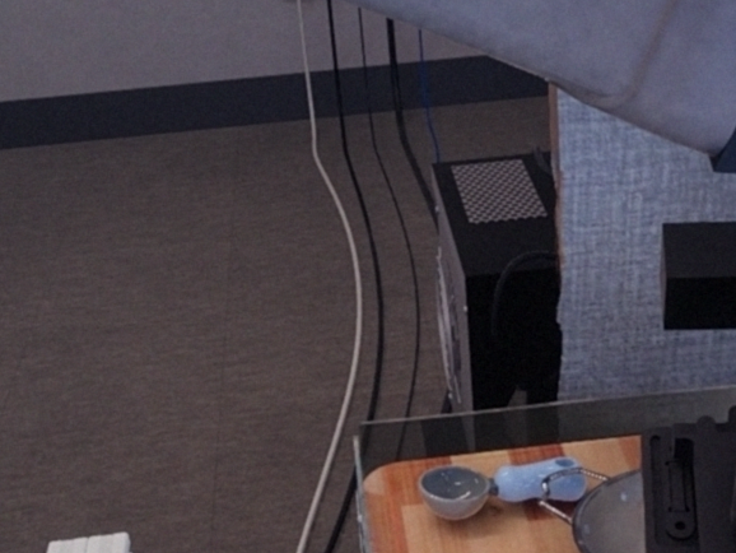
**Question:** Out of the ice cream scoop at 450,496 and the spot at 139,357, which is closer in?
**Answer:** ice cream scoop at 450,496

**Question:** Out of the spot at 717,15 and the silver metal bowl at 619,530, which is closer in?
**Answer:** spot at 717,15

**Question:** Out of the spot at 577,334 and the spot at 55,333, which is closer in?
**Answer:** spot at 577,334

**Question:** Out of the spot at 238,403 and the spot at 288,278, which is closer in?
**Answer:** spot at 238,403

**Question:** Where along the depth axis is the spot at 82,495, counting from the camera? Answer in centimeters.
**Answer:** 164

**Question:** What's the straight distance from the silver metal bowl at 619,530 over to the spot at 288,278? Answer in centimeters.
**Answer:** 157

